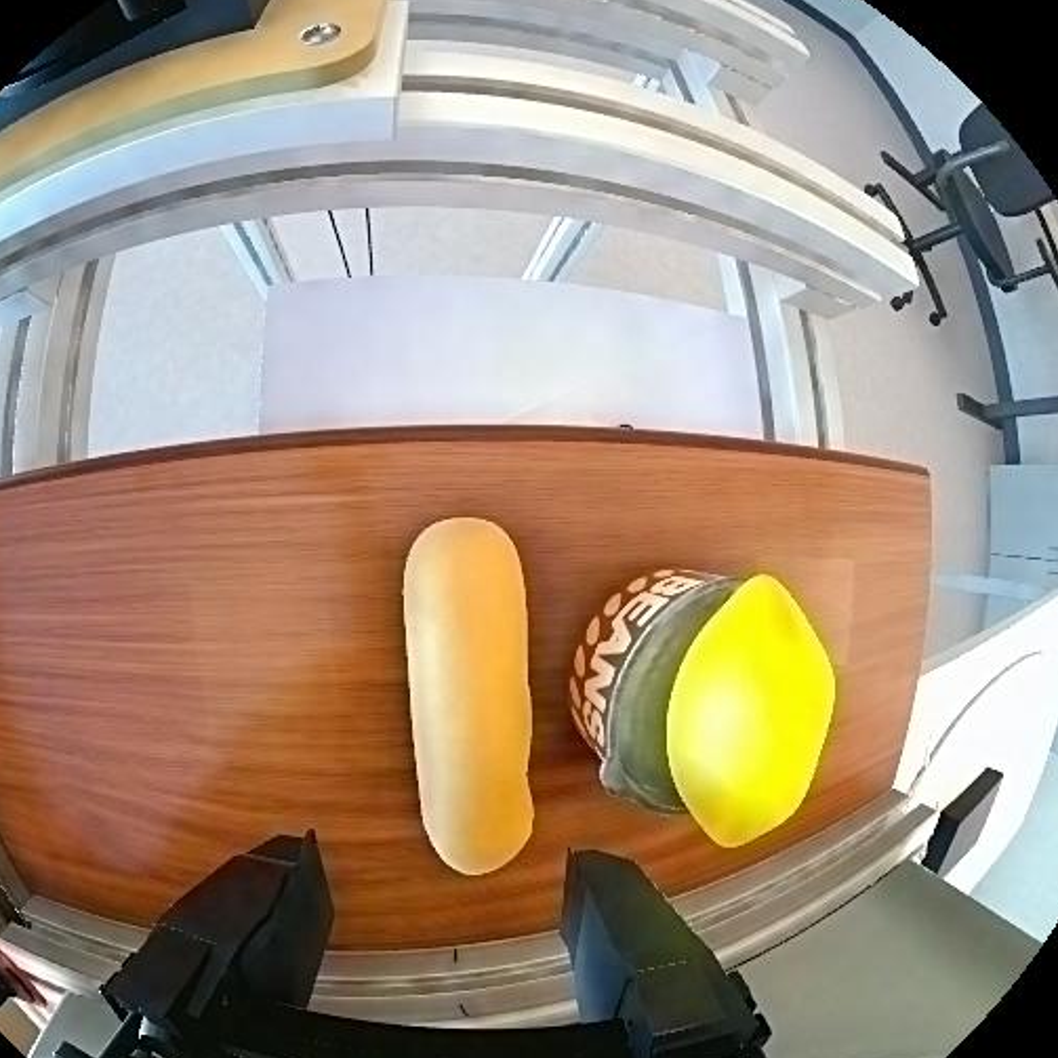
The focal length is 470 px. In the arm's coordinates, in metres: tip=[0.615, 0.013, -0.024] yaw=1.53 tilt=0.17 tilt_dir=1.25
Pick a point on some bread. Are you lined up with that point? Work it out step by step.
Bread: at (457, 650)
Where the gripper would land: (439, 829)
Offset right in the picture ≈ 0.005 m
Offset up in the picture ≈ 0.048 m
Picture right, in the arm's axes = (cos(yaw), sin(yaw)) = (cos(1.53), sin(1.53)) = (0.041, 0.999)
Picture up, in the arm's axes = (-sin(yaw), cos(yaw)) = (-0.999, 0.041)
Move = offset right * picture right + offset up * picture up = 0.005 * (0.041, 0.999) + 0.048 * (-0.999, 0.041) = (-0.048, 0.007) m
New position = tip + move = (0.615, 0.013) + (-0.048, 0.007) = (0.567, 0.020) m
Length of the move = sqrt((-0.048)^2 + 0.007^2) = 0.049 m
Lined up (within 0.02 m)? 0.049 >= 0.02, so no
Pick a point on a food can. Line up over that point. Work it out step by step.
Food can: at (638, 604)
Where the gripper would land: (439, 829)
Offset right in the picture ≈ 0.051 m
Offset up in the picture ≈ 0.053 m
Picture right, in the arm's axes = (cos(yaw), sin(yaw)) = (cos(1.53), sin(1.53)) = (0.041, 0.999)
Picture up, in the arm's axes = (-sin(yaw), cos(yaw)) = (-0.999, 0.041)
Move = offset right * picture right + offset up * picture up = 0.051 * (0.041, 0.999) + 0.053 * (-0.999, 0.041) = (-0.051, 0.053) m
New position = tip + move = (0.615, 0.013) + (-0.051, 0.053) = (0.564, 0.066) m
Length of the move = sqrt((-0.051)^2 + 0.053^2) = 0.074 m
Lined up already (within 0.02 m)? 0.074 >= 0.02, so no
